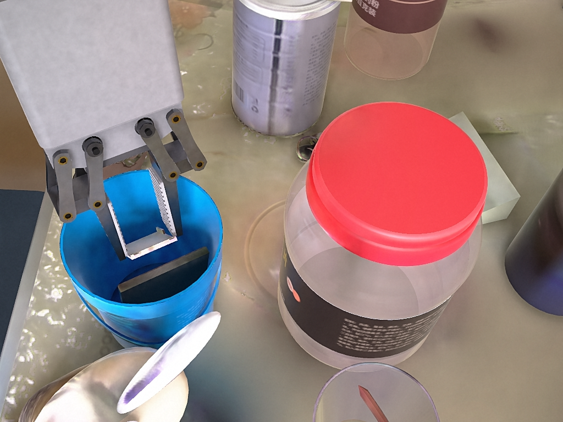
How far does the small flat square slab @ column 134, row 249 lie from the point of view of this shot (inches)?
19.8 inches
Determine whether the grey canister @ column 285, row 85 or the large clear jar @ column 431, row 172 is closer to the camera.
the large clear jar
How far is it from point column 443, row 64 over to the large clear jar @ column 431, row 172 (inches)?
15.3 inches
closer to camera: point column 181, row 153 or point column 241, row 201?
point column 181, row 153
